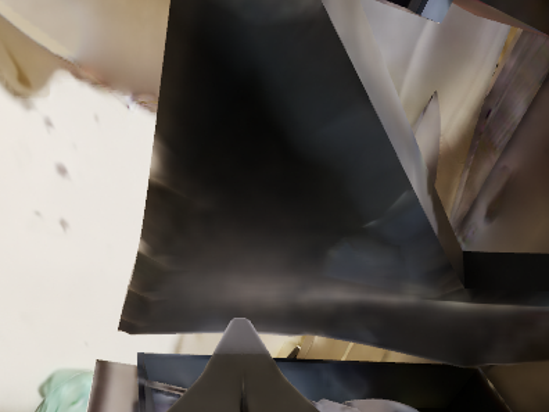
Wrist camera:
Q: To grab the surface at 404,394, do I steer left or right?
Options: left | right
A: right
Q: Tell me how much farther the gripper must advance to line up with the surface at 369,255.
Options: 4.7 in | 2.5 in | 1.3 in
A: 1.3 in
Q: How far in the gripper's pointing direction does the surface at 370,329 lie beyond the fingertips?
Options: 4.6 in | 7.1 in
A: 7.1 in
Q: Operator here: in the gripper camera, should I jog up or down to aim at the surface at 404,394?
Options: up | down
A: down
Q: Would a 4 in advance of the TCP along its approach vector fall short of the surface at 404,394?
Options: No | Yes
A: Yes
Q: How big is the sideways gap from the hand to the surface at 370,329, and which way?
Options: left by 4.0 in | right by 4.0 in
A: right by 4.0 in
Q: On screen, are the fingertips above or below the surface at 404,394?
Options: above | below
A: above
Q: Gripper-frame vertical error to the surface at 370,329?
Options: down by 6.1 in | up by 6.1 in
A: down by 6.1 in
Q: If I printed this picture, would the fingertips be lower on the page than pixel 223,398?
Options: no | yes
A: no
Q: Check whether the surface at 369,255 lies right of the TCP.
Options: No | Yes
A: Yes
